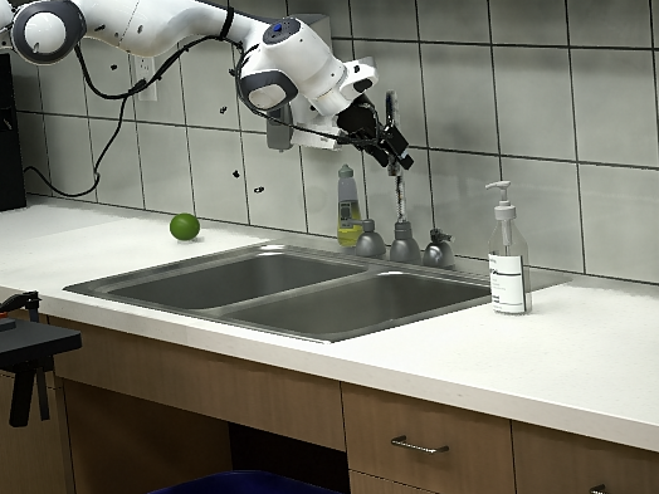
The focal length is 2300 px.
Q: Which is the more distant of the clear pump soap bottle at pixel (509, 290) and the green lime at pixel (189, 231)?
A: The green lime
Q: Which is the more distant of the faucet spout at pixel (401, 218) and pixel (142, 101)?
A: Pixel (142, 101)
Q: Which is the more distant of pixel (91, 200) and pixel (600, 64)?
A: Pixel (91, 200)
